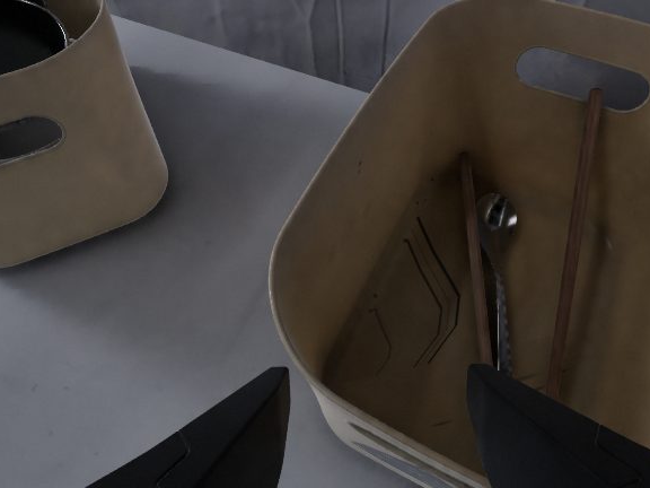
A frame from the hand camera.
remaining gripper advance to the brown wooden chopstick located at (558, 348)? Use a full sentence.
The along-axis distance from the fingertips to the brown wooden chopstick located at (558, 348) works out to 13.6 cm.
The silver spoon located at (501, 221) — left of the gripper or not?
no
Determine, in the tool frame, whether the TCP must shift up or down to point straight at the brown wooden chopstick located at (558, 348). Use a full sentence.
In the end effector's frame, pointing straight at the brown wooden chopstick located at (558, 348) requires the gripper to move down.
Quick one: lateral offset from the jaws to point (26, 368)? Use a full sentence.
The lateral move that lines the hand up with point (26, 368) is 21.2 cm left.
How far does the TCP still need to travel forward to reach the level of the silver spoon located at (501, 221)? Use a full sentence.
For the fingertips to be even with the silver spoon located at (501, 221), the arm must advance 23.9 cm.
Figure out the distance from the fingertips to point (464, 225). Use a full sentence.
Right now, point (464, 225) is 25.5 cm from the gripper tips.
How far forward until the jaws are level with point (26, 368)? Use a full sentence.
The forward offset of point (26, 368) from the gripper's fingertips along the approach axis is 16.6 cm.
